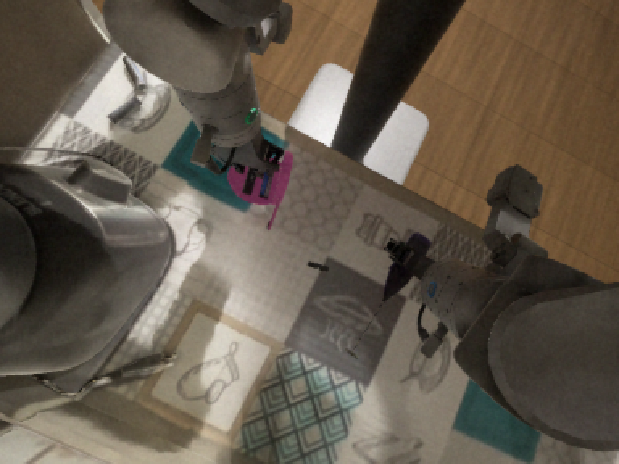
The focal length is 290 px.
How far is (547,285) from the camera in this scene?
13.8 cm

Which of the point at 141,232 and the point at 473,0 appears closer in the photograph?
the point at 141,232

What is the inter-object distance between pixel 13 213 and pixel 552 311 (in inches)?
14.66

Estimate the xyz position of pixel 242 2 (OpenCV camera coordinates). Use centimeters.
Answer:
(-2.5, -9.0, 11.7)

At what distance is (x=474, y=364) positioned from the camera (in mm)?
146

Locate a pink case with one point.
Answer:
(278,197)

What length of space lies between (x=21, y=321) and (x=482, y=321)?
0.35 m

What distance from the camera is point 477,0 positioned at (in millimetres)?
1483

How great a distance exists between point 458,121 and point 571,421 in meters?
1.55

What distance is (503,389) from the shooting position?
0.384 ft

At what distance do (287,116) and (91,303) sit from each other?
117.7 cm

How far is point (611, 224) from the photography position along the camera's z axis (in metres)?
1.35

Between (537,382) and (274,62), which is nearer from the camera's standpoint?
(537,382)

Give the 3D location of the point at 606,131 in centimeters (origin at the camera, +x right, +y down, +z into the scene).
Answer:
(158.8, -53.4, 142.5)

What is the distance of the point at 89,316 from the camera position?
32.2 cm

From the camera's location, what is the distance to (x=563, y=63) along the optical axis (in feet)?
4.81

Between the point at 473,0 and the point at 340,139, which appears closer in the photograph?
the point at 340,139

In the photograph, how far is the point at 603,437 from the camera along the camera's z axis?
0.10m
